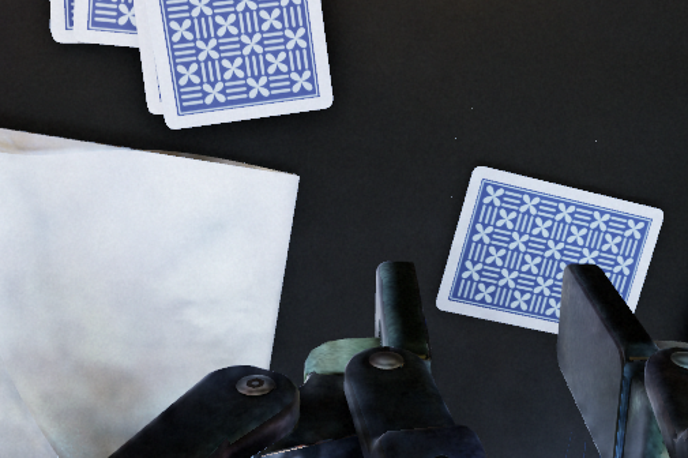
The hand is nearer to either the surface at (113, 387) or the surface at (504, 121), and that one is the surface at (504, 121).
The TCP must translate sideways to align with the blue playing card at (502, 273), by 4cm right.
Looking down the gripper's axis, the fingertips are behind the blue playing card at (502, 273) by 18cm.
